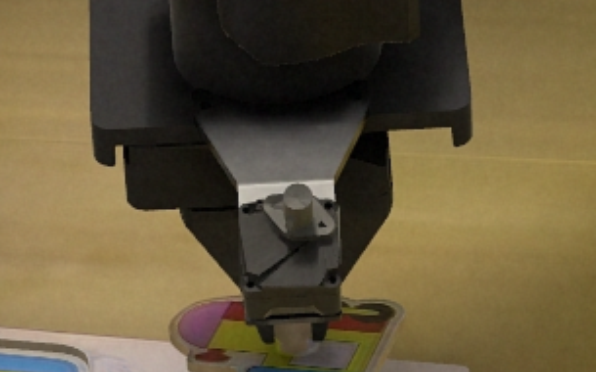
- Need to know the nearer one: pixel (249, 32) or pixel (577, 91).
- pixel (249, 32)
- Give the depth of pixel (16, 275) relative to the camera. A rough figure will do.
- 148 cm
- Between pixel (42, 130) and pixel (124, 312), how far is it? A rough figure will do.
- 13 cm
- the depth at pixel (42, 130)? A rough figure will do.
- 156 cm
